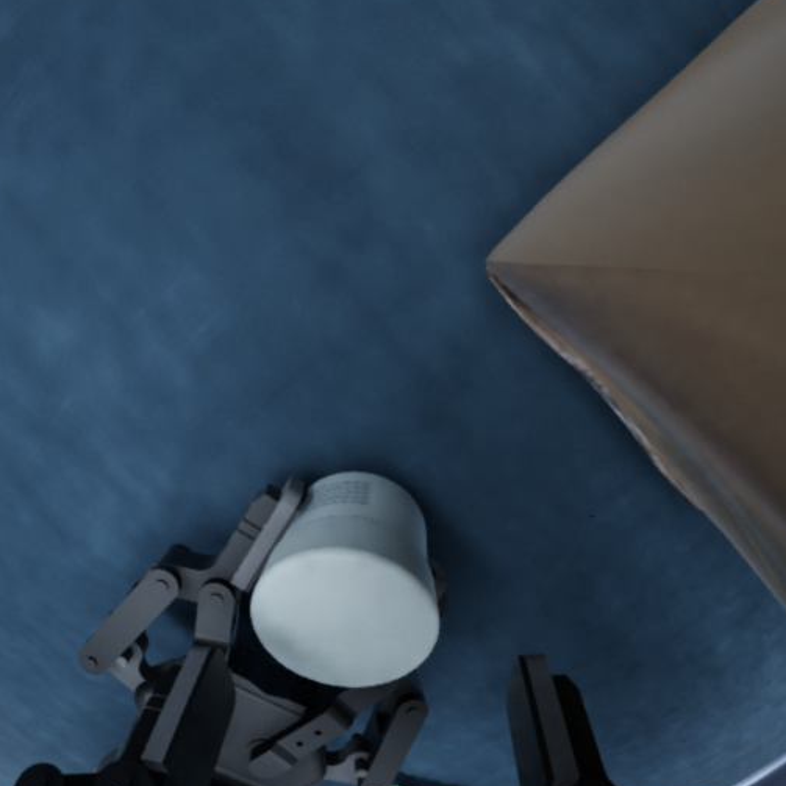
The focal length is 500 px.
How far above or below the gripper's pointing line is the point at (71, 421) in the wrist camera image?
1. down by 4.3 cm 2. up by 4.3 cm
Answer:
2
my fingertips and the point at (228, 124), less than 30 cm apart?
1. Yes 2. No
Answer:
1
how far ahead of the gripper tips is the point at (341, 511) along its axis
1. 10.5 cm 2. 4.0 cm 3. 6.5 cm
Answer:
2
Does the extended centerline of the gripper come within 4 cm of the point at (341, 511)?
1. Yes 2. No
Answer:
1
Work out how far the point at (71, 421) is from the camera's viewpoint.
1. 16.7 cm 2. 76.4 cm 3. 163.7 cm 4. 35.7 cm
Answer:
1
